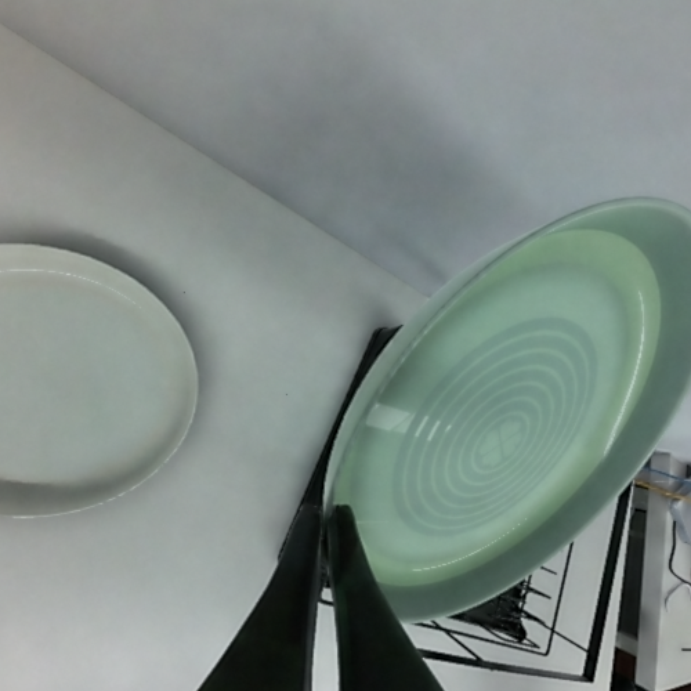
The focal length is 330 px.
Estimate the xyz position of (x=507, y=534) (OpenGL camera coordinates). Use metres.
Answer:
(0.094, -0.116, -0.173)

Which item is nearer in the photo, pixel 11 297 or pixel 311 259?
pixel 11 297

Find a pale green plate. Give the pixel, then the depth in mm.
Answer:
(618, 301), 142 mm

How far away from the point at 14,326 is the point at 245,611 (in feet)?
1.00

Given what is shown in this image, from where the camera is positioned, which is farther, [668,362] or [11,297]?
[11,297]

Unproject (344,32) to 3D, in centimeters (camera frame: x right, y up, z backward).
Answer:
(-0.3, 16.9, -23.3)

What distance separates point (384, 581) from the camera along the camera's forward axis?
0.13 metres

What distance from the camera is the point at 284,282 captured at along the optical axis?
1.166ft

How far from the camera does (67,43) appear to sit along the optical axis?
27.9cm

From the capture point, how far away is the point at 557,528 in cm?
17.3

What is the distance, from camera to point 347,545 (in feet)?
0.24

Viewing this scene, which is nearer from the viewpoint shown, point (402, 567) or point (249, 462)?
point (402, 567)

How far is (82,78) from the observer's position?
29.8 centimetres

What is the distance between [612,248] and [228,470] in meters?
0.30

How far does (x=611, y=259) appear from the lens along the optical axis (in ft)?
0.43

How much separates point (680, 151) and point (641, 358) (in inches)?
6.41

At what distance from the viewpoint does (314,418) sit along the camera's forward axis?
13.43 inches

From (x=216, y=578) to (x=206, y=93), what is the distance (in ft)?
1.31

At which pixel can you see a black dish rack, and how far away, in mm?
(603,608), 365 mm
